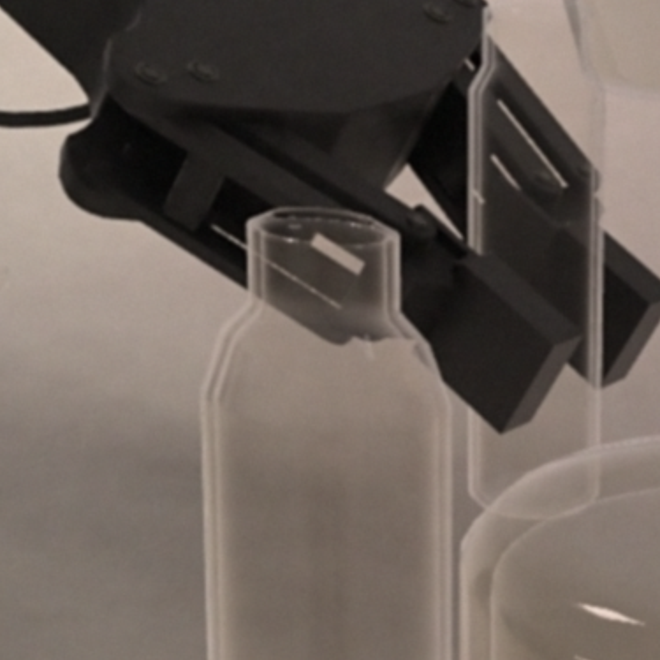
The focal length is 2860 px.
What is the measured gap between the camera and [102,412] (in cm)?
51.8

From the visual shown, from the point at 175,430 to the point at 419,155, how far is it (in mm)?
72

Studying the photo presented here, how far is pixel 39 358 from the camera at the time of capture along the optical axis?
54.9cm

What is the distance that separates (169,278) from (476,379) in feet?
0.602

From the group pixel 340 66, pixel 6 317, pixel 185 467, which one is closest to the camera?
pixel 340 66

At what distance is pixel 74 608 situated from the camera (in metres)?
0.431

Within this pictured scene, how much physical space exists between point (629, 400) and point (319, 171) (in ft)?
0.390

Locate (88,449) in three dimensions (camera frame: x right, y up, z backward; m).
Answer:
(-0.042, -0.021, -0.499)

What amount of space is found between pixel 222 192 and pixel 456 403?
101 mm

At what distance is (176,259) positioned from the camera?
2.020ft

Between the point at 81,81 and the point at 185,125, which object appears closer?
the point at 185,125

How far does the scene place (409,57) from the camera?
0.460 metres

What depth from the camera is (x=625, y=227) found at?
0.641 metres

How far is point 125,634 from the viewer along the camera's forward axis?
1.383 feet

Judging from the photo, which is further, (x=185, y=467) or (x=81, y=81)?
(x=185, y=467)

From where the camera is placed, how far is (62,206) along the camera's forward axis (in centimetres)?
65.8

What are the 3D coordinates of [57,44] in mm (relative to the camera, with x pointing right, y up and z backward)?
(-44, 46, -459)
